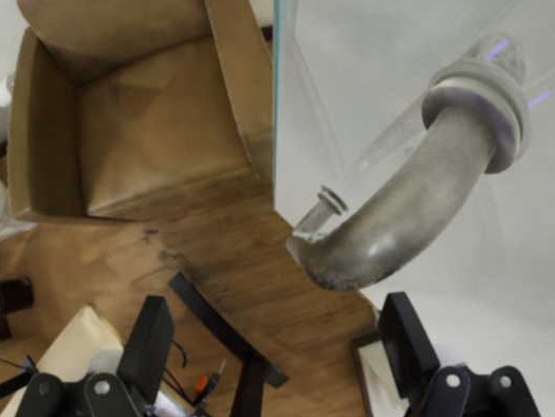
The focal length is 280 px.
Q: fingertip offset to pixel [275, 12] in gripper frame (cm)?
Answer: 0.1 centimetres to the left; 11.1 centimetres up; 2.9 centimetres forward
